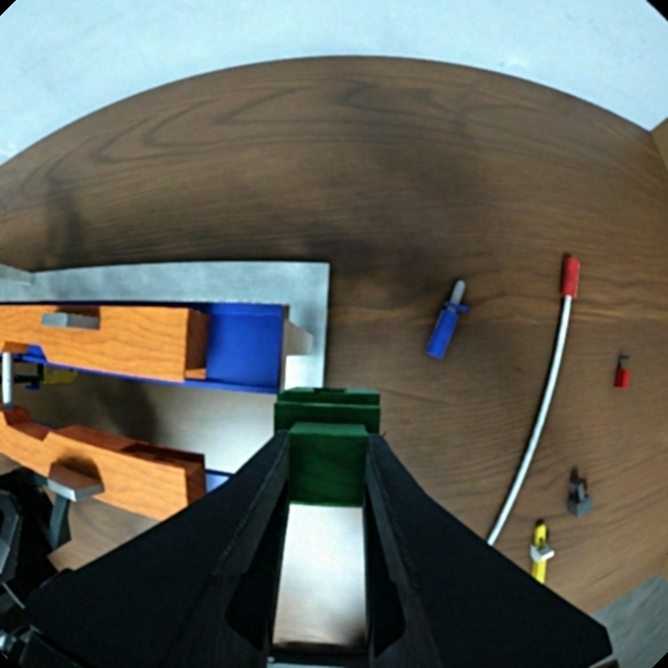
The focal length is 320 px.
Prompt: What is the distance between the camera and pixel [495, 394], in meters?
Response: 0.265 m

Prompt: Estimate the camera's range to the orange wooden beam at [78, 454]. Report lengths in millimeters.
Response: 101 mm

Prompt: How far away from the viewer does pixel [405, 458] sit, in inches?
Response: 10.4 in

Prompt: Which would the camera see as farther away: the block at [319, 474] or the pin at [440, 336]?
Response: the pin

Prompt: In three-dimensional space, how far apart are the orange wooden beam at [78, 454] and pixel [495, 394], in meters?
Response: 0.308 m

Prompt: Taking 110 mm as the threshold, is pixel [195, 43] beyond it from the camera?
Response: yes

